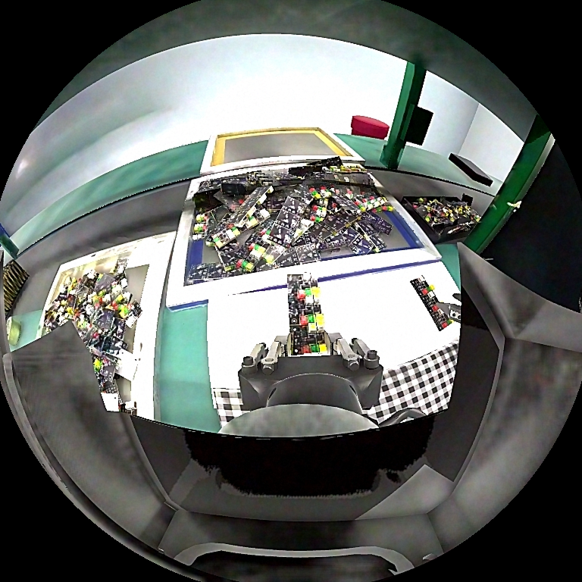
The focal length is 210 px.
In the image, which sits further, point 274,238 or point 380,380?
point 274,238

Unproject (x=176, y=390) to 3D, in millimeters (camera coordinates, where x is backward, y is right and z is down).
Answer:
(-236, -157, 137)

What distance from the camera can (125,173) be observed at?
586 mm

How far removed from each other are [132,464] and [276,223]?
0.353m

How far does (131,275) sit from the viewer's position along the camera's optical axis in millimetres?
327

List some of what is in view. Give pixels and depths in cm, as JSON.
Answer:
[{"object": "circuit board strip", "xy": [306, 343], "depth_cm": 22.5}, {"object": "shallow rectangular tray", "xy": [257, 151], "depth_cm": 60.0}]

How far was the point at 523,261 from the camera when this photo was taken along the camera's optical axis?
0.830 feet

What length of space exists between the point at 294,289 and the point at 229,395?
15.3cm

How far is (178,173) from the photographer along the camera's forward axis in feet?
1.748

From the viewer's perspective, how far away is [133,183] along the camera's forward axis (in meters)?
0.529

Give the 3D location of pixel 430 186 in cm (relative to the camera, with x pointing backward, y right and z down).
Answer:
(-58.8, 51.2, -38.4)

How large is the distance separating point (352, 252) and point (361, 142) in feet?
2.386

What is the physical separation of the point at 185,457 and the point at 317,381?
8.0 centimetres

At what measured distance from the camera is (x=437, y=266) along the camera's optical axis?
0.361 m

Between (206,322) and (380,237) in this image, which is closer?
(206,322)

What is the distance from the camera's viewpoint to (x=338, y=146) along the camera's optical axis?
65.4 centimetres

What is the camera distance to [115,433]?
0.013m

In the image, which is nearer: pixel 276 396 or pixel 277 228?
pixel 276 396
